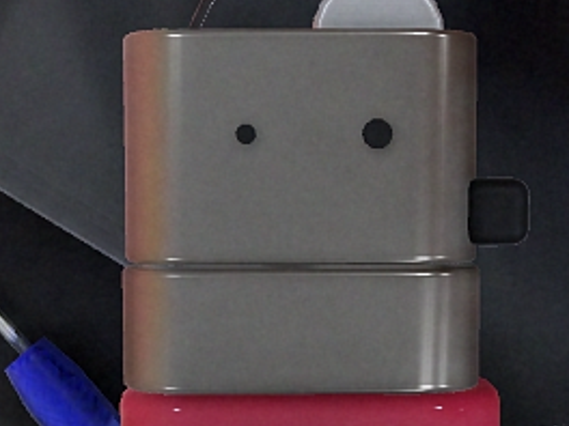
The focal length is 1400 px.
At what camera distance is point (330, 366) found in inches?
3.16

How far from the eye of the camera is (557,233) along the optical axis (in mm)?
131

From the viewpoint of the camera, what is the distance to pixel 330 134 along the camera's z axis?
0.08 metres

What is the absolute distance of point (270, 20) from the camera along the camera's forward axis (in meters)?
0.13

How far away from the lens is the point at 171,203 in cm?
8.1

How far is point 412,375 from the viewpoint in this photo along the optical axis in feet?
0.26

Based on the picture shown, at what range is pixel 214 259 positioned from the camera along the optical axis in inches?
3.17
